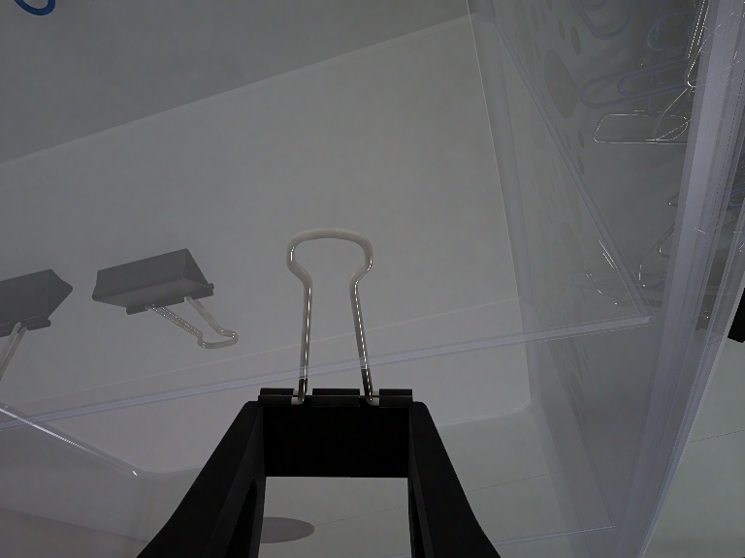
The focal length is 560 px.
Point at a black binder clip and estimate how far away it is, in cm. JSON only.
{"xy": [355, 423], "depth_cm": 11.8}
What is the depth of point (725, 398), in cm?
23.5
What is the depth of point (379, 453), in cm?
11.8
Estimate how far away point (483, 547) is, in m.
0.08
